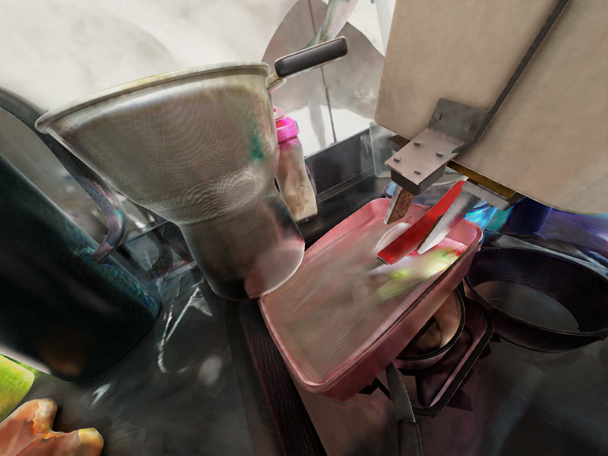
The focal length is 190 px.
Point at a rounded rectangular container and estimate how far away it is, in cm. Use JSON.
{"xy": [479, 330], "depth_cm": 20.8}
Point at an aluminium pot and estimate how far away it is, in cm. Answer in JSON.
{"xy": [207, 126], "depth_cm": 12.1}
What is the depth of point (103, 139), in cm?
11.0
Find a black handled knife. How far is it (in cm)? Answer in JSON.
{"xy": [394, 379], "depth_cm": 17.7}
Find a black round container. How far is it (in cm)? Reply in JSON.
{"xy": [512, 267], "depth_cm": 25.1}
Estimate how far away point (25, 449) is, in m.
0.131
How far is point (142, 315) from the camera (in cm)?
22.4
